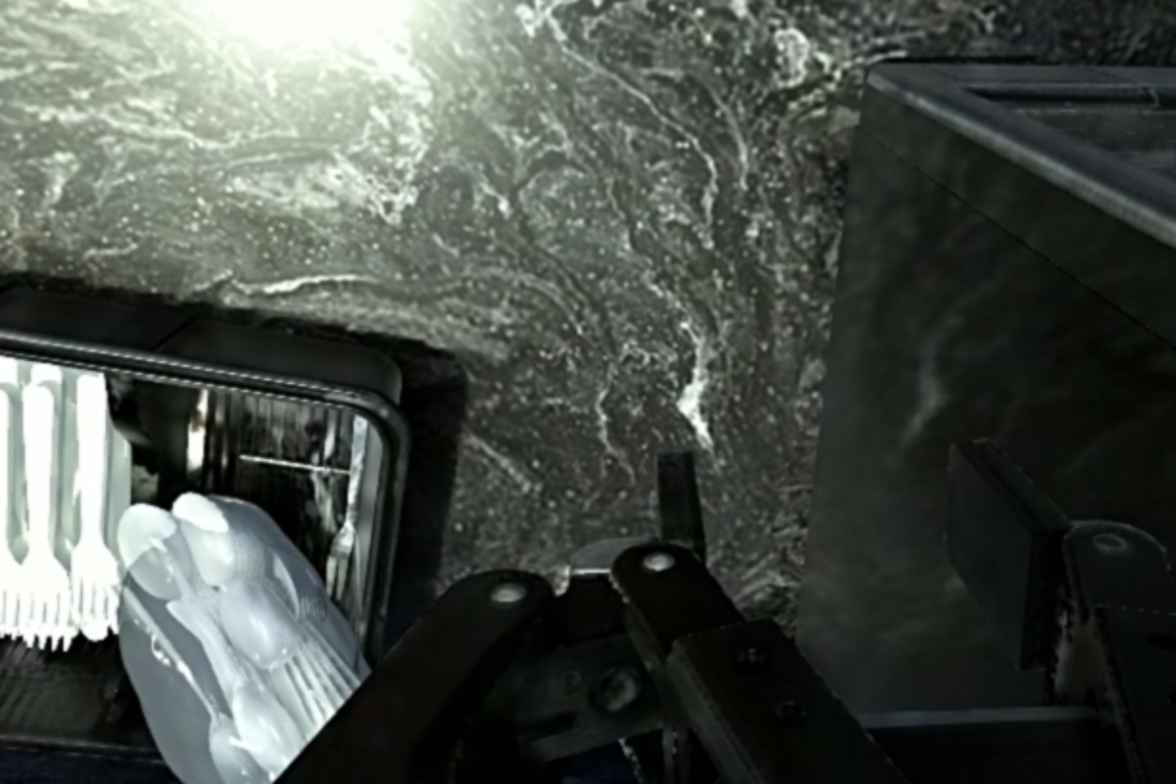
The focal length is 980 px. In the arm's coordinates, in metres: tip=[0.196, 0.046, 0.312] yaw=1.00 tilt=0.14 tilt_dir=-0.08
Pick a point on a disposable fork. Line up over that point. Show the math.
Disposable fork: at (91, 439)
Spot straight below the gripper: (649, 127)
Error right in the picture ≈ -0.270 m
Error up in the picture ≈ -0.118 m
Picture right, in the arm's axes = (cos(yaw), sin(yaw)) = (cos(1.00), sin(1.00)) = (0.540, 0.841)
Picture up, in the arm's axes = (-sin(yaw), cos(yaw)) = (-0.841, 0.540)
Move = error right × picture right + error up × picture up = -0.270 × (0.540, 0.841) + (-0.118) × (-0.841, 0.540) = (-0.047, -0.291) m
Target = tip + move = (0.196, 0.046) + (-0.047, -0.291) = (0.149, -0.245) m
Distance to move = √((-0.047)² + (-0.291)²) = 0.295 m
Lined up already (within 0.02 m)? 0.295 ≥ 0.02, so no
